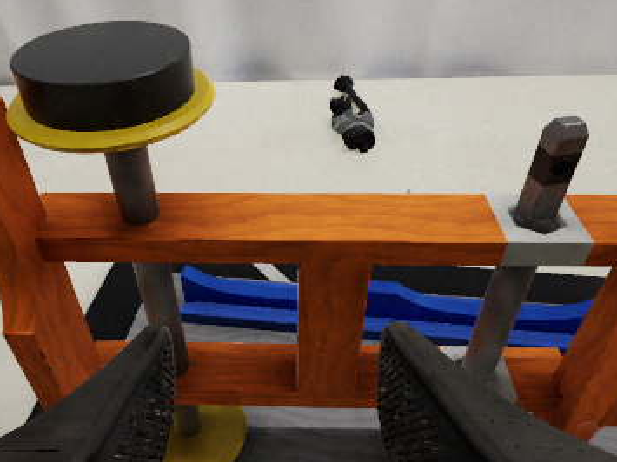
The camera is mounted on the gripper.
The segment joining the surface at (174, 37) and the axle located at (562, 131) has a length of 86 mm.
Behind the surface at (376, 252), at a greater camera distance, sits the surface at (444, 172), by 259 mm.
The picture puts the axle located at (562, 131) at a depth of 116 mm.
